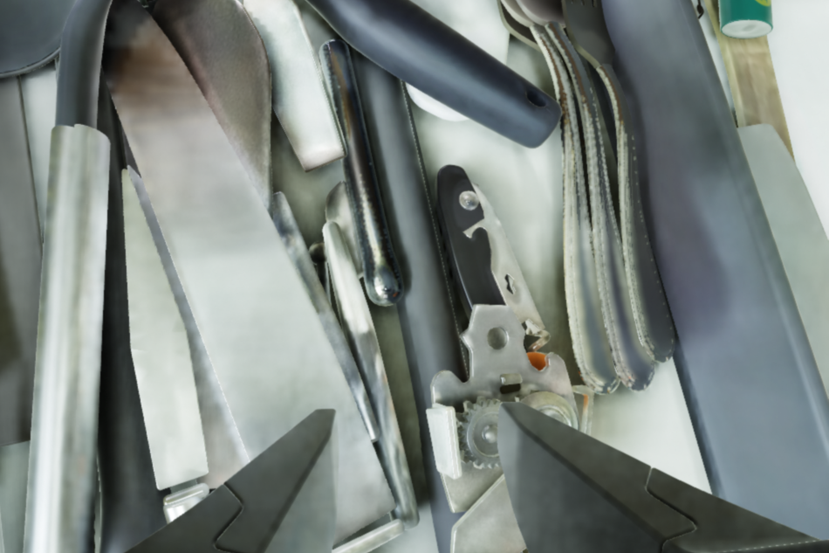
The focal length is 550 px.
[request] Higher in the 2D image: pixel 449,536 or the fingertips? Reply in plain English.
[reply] In the 2D image, the fingertips appear higher than pixel 449,536.
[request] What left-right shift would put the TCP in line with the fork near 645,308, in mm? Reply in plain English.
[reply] To line the gripper up with the fork near 645,308, it needs to move 98 millimetres right.
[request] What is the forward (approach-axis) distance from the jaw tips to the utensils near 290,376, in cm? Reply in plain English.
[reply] The approach-axis offset between the TCP and the utensils near 290,376 is 6.9 centimetres.
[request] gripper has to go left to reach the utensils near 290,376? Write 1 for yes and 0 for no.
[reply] 1
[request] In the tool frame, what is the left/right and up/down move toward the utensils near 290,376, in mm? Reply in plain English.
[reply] In the tool frame, pointing the fingers straight at the utensils near 290,376 calls for a shift of 35 millimetres left and 19 millimetres down.
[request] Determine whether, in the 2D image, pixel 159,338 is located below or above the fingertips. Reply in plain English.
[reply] In the 2D image, pixel 159,338 is above the fingertips.
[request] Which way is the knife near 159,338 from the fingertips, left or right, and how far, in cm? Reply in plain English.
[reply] The sideways correction needed to align the end effector with the knife near 159,338 is 7.5 centimetres left.
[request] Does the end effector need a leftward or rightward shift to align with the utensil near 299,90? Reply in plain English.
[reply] Aligning the TCP with the utensil near 299,90 requires a shift to the left.
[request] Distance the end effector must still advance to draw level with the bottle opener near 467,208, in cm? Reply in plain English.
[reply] The gripper's remaining advance to be level with the bottle opener near 467,208 is 10.9 centimetres.
